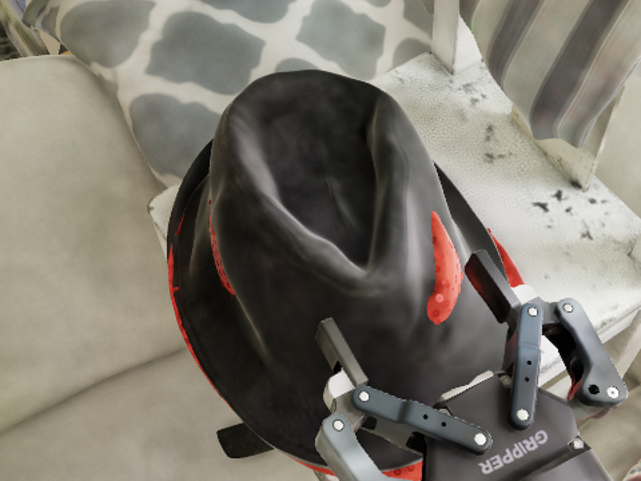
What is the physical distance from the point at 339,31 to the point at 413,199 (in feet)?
1.36

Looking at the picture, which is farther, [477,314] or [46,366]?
[46,366]

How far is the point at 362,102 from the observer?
57.5 centimetres

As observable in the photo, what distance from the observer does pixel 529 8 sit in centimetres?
52.9

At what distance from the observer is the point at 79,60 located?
2.845 ft

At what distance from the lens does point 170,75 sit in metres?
0.81

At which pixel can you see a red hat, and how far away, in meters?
(445, 266), 0.510 meters

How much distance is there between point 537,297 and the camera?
0.47m

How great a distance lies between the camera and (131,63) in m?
0.81

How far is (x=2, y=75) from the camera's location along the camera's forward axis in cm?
83.5

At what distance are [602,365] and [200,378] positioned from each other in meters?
0.51

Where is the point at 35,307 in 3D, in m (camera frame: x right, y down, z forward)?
(-0.257, 0.061, 0.837)

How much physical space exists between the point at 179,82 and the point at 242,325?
0.32m

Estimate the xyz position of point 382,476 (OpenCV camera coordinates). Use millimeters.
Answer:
(28, 106, 411)

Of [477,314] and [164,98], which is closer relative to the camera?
[477,314]

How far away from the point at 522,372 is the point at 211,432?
47.0 centimetres

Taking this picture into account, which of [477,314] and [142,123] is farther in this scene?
[142,123]

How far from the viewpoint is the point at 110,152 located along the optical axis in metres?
0.86
